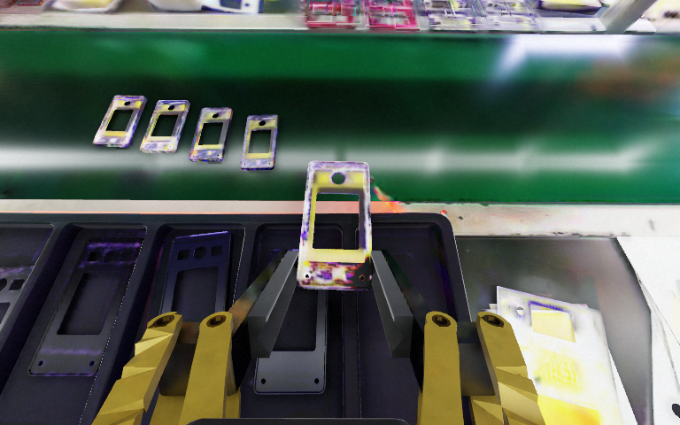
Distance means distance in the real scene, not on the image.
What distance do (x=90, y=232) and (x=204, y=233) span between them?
0.353 feet

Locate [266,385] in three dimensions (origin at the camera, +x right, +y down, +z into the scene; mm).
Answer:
(-53, 125, 151)

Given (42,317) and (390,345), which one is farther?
(42,317)

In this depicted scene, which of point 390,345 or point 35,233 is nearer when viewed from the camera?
point 390,345

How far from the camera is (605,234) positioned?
0.283 meters

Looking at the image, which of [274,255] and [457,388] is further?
[274,255]

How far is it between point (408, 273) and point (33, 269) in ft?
1.031

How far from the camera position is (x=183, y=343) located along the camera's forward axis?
0.229 ft

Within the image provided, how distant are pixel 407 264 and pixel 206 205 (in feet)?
0.907

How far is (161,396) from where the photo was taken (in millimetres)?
75

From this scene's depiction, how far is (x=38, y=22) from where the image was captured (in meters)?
0.441

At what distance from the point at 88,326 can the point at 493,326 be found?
0.279 metres

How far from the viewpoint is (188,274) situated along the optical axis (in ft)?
0.607

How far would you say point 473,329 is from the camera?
2.98 inches

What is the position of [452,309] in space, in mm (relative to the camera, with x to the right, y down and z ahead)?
(90, 78, 169)

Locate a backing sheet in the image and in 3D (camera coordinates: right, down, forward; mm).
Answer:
(582,379), at (255, 176, 221)

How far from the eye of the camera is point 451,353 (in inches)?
2.38

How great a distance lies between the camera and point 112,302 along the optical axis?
171mm
